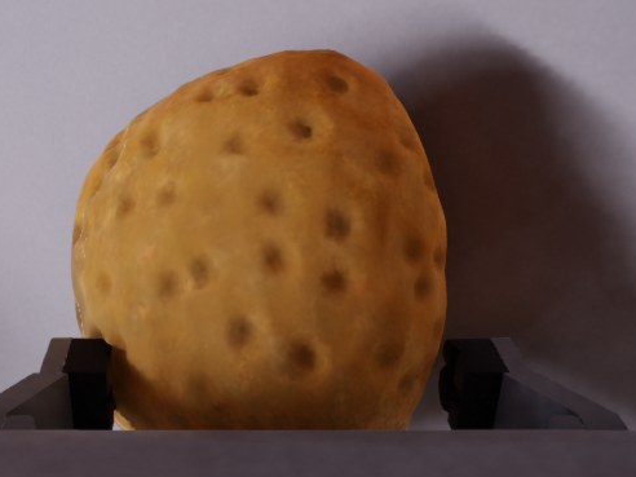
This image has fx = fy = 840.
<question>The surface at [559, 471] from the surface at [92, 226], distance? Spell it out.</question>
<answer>One hundred thirteen millimetres</answer>
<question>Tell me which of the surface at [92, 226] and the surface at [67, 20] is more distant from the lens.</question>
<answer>The surface at [67, 20]</answer>
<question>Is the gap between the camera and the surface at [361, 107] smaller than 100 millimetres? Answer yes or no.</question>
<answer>No</answer>
